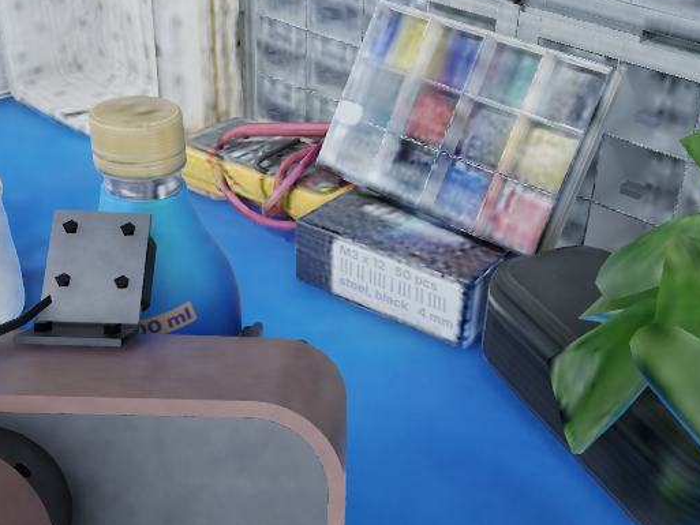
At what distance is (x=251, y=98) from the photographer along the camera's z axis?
820mm

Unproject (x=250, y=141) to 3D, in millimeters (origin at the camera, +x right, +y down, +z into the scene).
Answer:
(-81, -101, 751)

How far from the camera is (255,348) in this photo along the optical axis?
0.807 ft

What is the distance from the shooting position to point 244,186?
710mm

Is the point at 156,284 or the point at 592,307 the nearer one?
the point at 156,284

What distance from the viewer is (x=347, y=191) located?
657 millimetres

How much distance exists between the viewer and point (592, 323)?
48.2 cm

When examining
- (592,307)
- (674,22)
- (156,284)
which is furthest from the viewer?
(674,22)

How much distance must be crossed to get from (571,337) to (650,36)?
8.58 inches

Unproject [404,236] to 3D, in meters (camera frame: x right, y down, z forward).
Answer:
(0.038, -0.018, 0.600)

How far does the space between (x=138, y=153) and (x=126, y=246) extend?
0.133ft

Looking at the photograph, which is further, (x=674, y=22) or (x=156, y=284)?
(x=674, y=22)

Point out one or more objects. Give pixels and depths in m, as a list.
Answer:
- clear parts box (420,147): 0.607 m

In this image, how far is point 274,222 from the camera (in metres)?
0.673

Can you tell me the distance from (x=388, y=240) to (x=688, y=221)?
9.14 inches

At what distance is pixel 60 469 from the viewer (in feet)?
0.613

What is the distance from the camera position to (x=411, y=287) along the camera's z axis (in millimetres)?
578

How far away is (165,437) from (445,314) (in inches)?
15.64
